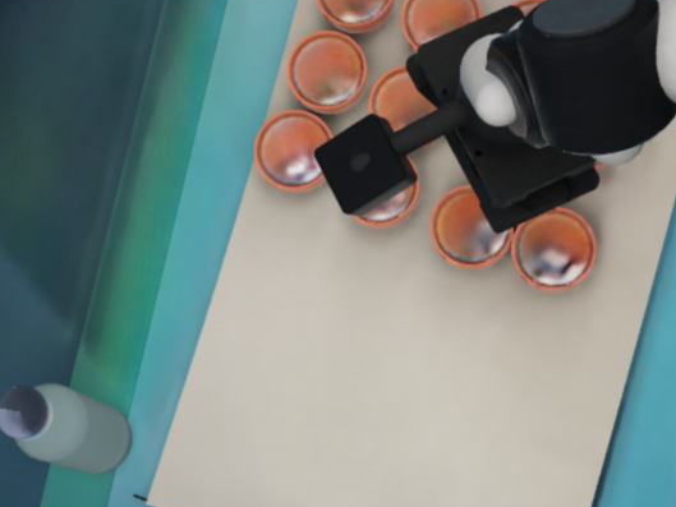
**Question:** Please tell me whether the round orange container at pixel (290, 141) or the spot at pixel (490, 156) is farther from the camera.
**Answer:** The round orange container at pixel (290, 141)

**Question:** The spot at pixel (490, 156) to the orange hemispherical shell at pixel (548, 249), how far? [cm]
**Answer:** 21.4 cm

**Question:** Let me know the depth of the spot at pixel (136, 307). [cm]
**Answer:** 115.3 cm

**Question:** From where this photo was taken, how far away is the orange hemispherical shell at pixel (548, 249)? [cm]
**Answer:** 108.2 cm

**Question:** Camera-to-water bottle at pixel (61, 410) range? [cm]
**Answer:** 100.1 cm

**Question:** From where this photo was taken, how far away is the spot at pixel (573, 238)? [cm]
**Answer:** 108.1 cm

